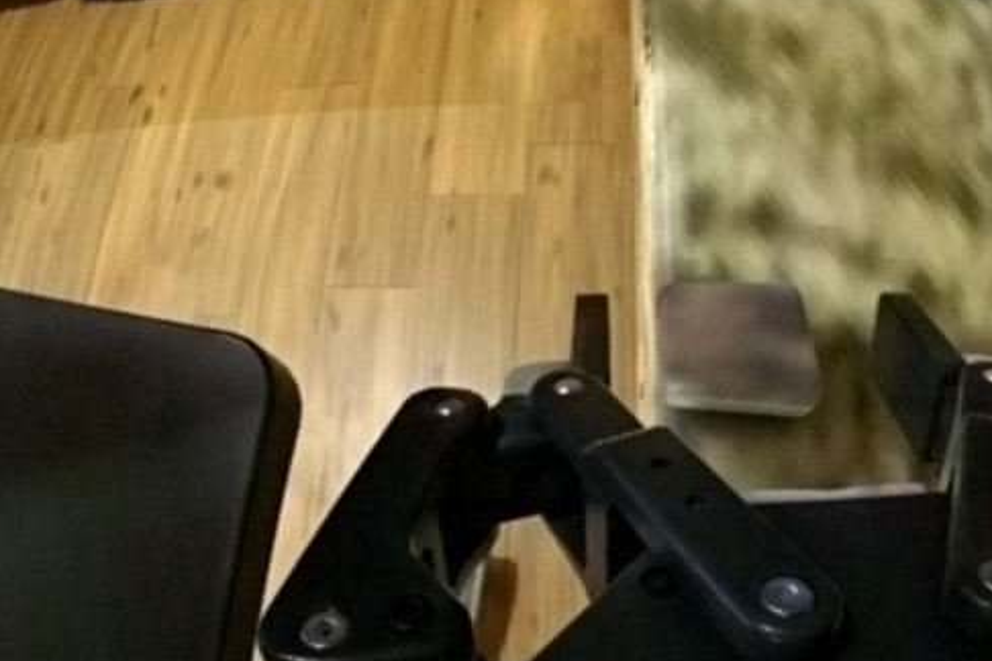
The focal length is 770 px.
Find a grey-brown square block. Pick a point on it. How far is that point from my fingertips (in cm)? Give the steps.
Where the fingertips would meet: pixel (742, 323), depth ≈ 17.3 cm
Grey-brown square block: pixel (697, 347), depth ≈ 17.0 cm
Ahead = object depth - fingertip depth = 17.0 - 17.3 = -0.3 cm
Right of the fingertips ≈ -1.1 cm
Down from the fingertips ≈ 0.5 cm
Total distance = √(ahead² + right² + down²) = √((-0.3)² + (-1.1)² + 0.5²) = 1.2 cm
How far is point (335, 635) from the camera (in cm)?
7.4
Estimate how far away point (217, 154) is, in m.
1.22
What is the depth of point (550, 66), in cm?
125.7
